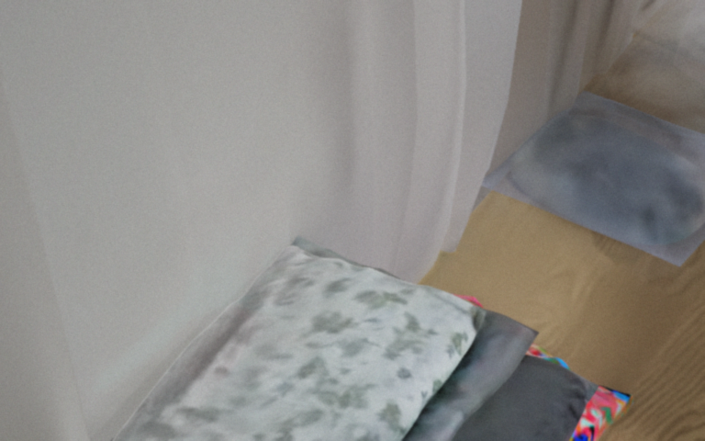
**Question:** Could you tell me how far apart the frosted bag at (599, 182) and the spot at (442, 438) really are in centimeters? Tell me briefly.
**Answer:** Roughly 47.9 cm in a straight line.

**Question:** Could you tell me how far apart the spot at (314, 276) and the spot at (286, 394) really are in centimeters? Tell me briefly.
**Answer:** Roughly 10.7 cm in a straight line.

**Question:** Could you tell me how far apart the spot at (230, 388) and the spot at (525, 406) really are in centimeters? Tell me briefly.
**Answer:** Roughly 19.5 cm in a straight line.

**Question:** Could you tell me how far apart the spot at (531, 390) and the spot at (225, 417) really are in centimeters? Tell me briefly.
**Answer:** Roughly 20.5 cm in a straight line.

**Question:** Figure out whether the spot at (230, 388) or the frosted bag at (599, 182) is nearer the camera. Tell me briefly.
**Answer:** The spot at (230, 388) is closer.

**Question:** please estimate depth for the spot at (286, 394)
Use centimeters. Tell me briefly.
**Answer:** Maybe 82.3 cm.

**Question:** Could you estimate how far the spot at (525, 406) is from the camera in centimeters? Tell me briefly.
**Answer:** Approximately 83.8 cm.

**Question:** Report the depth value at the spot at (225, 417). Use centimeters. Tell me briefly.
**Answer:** Maybe 80.9 cm.

